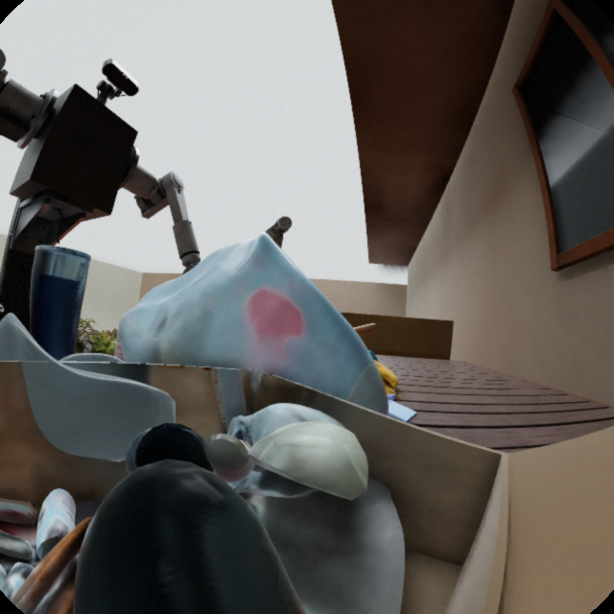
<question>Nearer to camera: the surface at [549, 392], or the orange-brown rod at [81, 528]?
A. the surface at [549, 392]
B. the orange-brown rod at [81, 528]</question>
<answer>B</answer>
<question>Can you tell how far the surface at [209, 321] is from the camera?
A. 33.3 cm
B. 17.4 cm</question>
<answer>B</answer>
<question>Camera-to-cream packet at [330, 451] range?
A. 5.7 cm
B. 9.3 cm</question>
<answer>A</answer>
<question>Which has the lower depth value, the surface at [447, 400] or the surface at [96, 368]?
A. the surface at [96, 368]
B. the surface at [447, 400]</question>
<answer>A</answer>
